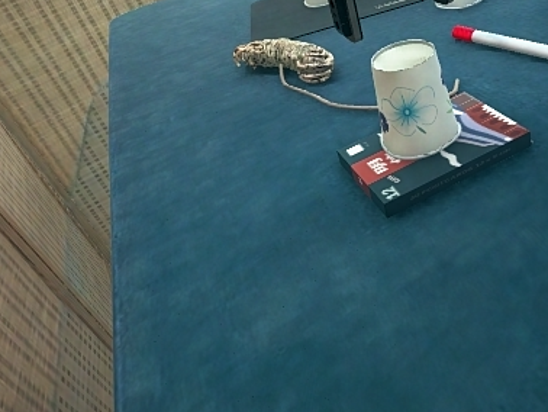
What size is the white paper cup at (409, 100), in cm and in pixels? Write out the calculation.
Real span: about 10.2 cm
Edges: (390, 45), (428, 156)
Span in the image = sqrt((428 - 390)^2 + (156 - 45)^2) = 117 px
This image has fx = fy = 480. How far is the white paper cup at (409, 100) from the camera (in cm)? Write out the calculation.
Depth = focal length * real span / span in the image = 480 * 10.2 / 117 = 41.8 cm
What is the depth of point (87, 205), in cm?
143.1
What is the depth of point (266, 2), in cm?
92.4
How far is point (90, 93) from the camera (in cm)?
130.3
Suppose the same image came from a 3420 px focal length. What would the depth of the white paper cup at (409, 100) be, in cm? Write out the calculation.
Depth = focal length * real span / span in the image = 3420 * 10.2 / 117 = 298.2 cm
